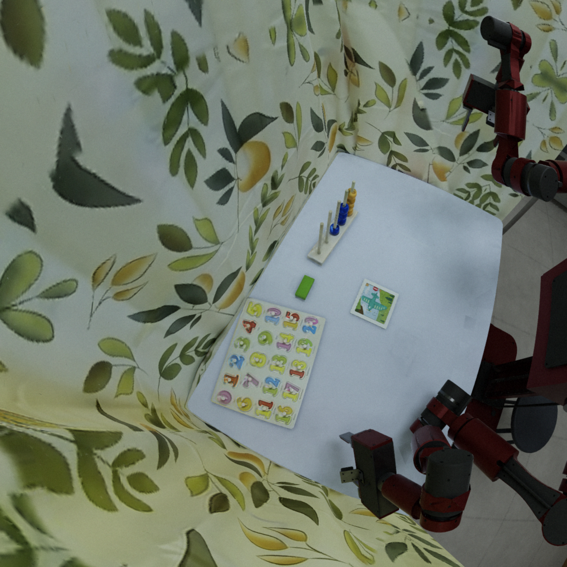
As the crow flies, the jigsaw puzzle board near <385, 325> to the number peg puzzle board near <273, 349> is 29cm.
As the crow flies, the spot at pixel <501, 411> to the wooden peg stand near <315, 254> is 110cm.
As the crow flies, the spot at pixel <297, 296> to the spot at pixel <296, 398> is 26cm.
As the crow flies, the spot at pixel <380, 287> to the spot at pixel <429, 506> is 57cm.
As the crow flies, the spot at pixel <378, 460> to the spot at pixel <258, 336> is 42cm.
From the viewpoint of this photo, the jigsaw puzzle board near <385, 325> is 69cm away.
